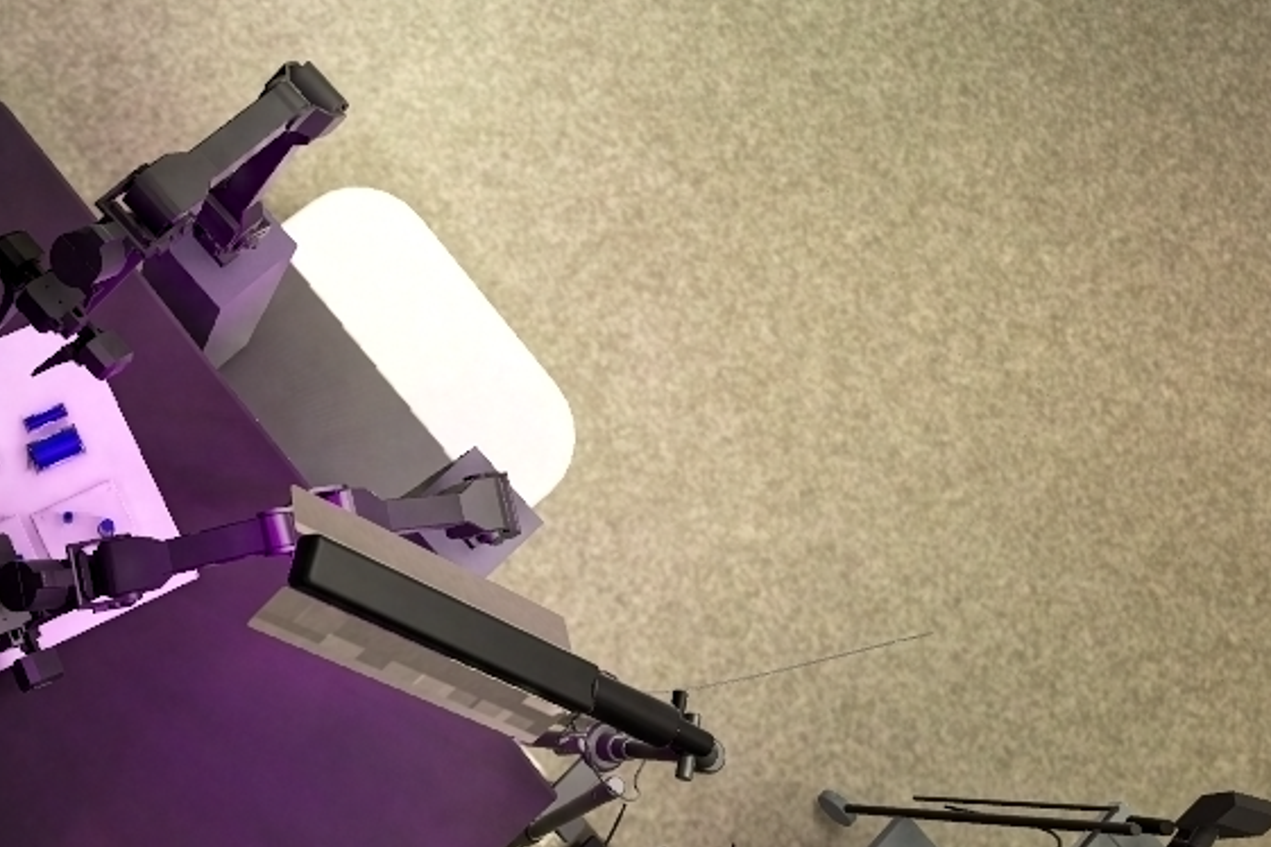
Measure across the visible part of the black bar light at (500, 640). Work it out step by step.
Actual size ~ 13.6 cm
Edges: (464, 716), (522, 595)
Apparent size = sqrt((522 - 464)**2 + (716 - 595)**2) = 134 px
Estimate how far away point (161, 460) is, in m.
2.101
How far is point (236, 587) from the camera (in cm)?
209.3
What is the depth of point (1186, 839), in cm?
224.0
